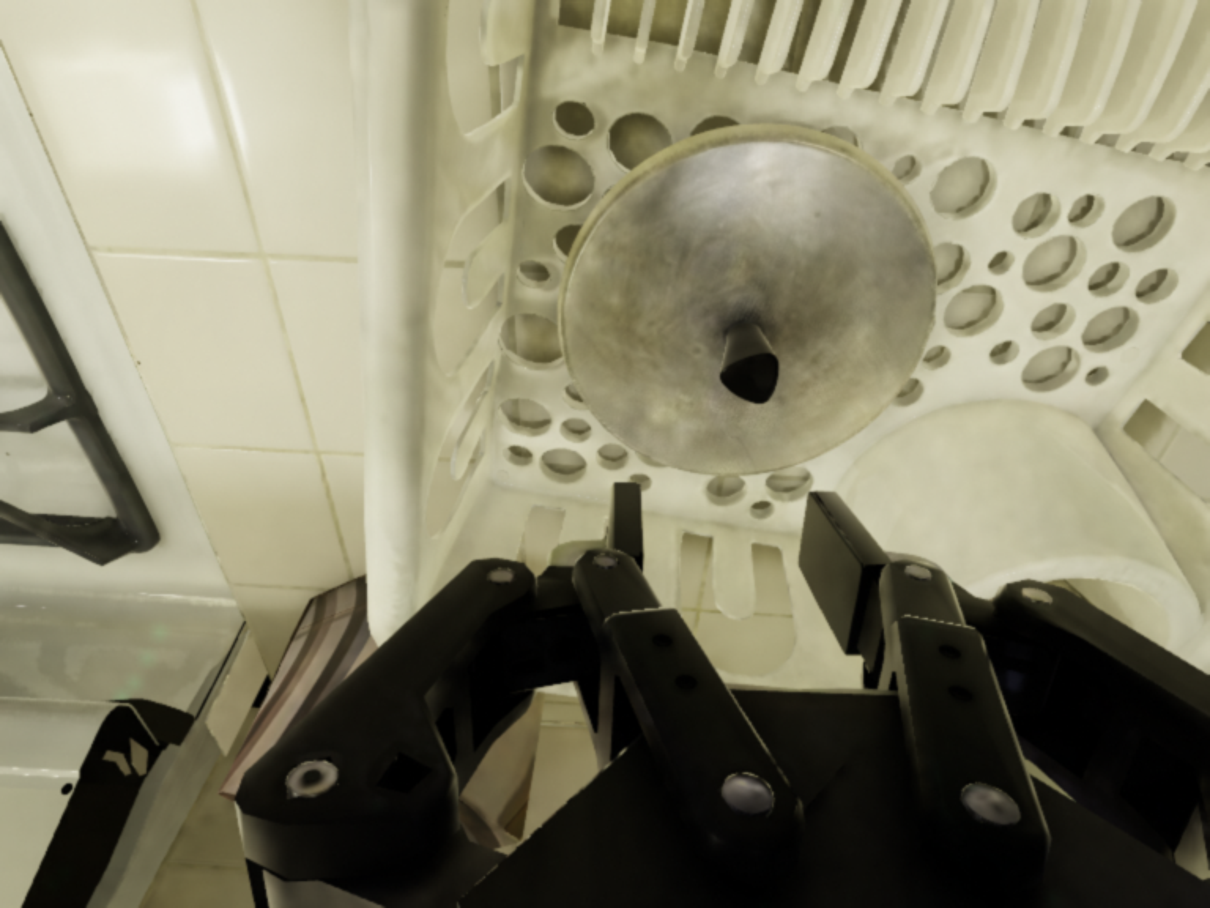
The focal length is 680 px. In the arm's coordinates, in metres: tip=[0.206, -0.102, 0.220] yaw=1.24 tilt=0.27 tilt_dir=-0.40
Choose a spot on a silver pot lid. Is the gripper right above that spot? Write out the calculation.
Silver pot lid: pixel (790, 333)
Where the gripper would land: (692, 310)
Offset right in the picture ~ 0.041 m
Offset up in the picture ~ -0.008 m
Picture right, in the arm's axes = (cos(yaw), sin(yaw)) = (cos(1.24), sin(1.24)) = (0.325, 0.946)
Picture up, in the arm's axes = (-sin(yaw), cos(yaw)) = (-0.946, 0.325)
Move = offset right * picture right + offset up * picture up = 0.041 * (0.325, 0.946) + (-0.008) * (-0.946, 0.325) = (0.021, 0.036) m
Target = tip + move = (0.206, -0.102) + (0.021, 0.036) = (0.227, -0.066) m
Length of the move = sqrt(0.021**2 + 0.036**2) = 0.042 m
Lined up (within 0.02 m)? 0.042 >= 0.02, so no
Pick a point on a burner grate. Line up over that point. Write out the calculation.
Burner grate: pixel (57, 372)
Where the gripper would land: (692, 310)
Offset right in the picture ~ -0.321 m
Offset up in the picture ~ -0.074 m
Picture right, in the arm's axes = (cos(yaw), sin(yaw)) = (cos(1.24), sin(1.24)) = (0.325, 0.946)
Picture up, in the arm's axes = (-sin(yaw), cos(yaw)) = (-0.946, 0.325)
Move = offset right * picture right + offset up * picture up = -0.321 * (0.325, 0.946) + (-0.074) * (-0.946, 0.325) = (-0.034, -0.328) m
Target = tip + move = (0.206, -0.102) + (-0.034, -0.328) = (0.172, -0.430) m
Length of the move = sqrt((-0.034)**2 + (-0.328)**2) = 0.330 m
Lined up before moving (within 0.02 m)? 0.330 >= 0.02, so no
